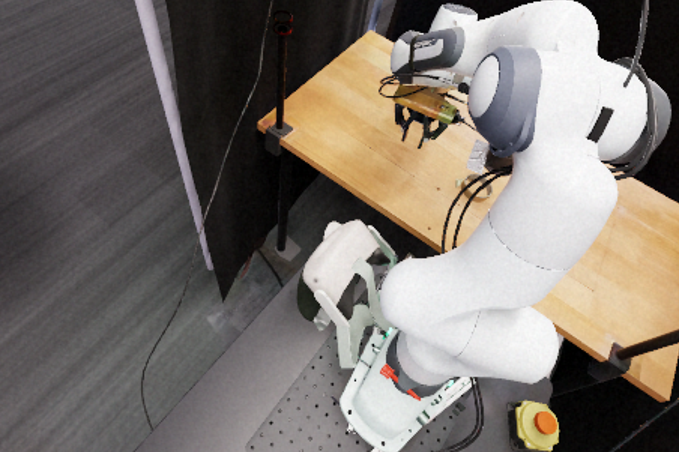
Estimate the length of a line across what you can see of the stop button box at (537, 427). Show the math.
True size ~ 9.9 cm
Opposite edges: (509, 427), (558, 427)
Size in the image = 558 - 509 = 49 px
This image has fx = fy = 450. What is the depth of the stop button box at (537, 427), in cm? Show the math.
Depth = focal length * true size / size in the image = 450 * 9.9 / 49 = 90.9 cm
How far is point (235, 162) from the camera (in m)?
1.321
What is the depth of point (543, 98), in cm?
44.9
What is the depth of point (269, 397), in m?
0.892
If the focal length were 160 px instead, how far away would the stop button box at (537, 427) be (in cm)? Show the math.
Depth = focal length * true size / size in the image = 160 * 9.9 / 49 = 32.3 cm
